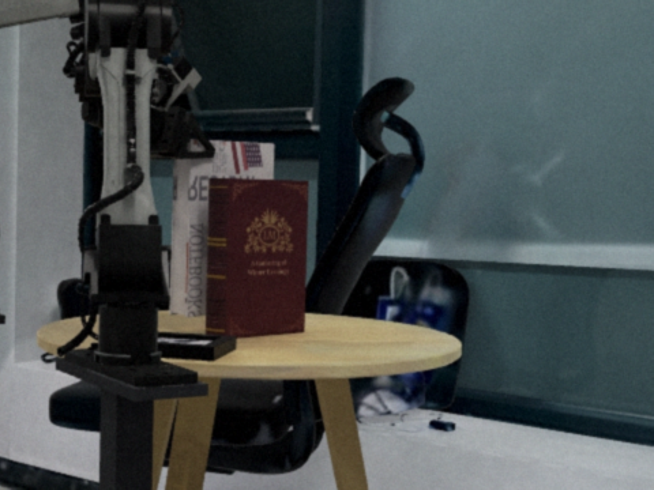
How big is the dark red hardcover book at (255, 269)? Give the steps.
Actual size ≈ 22.4 cm
Edge pixels: (254, 337), (258, 179)
Size in pixels = sqrt((258 - 254)^2 + (337 - 179)^2) = 158 px
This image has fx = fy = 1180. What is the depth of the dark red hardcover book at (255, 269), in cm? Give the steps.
Distance = focal length * actual size / size in pixels = 1180 * 22.4 / 158 = 167.3 cm
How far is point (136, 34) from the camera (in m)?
1.252
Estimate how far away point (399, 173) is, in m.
2.385
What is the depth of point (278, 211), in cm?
168.9
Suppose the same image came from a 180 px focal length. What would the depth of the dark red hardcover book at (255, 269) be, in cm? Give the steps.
Distance = focal length * actual size / size in pixels = 180 * 22.4 / 158 = 25.5 cm
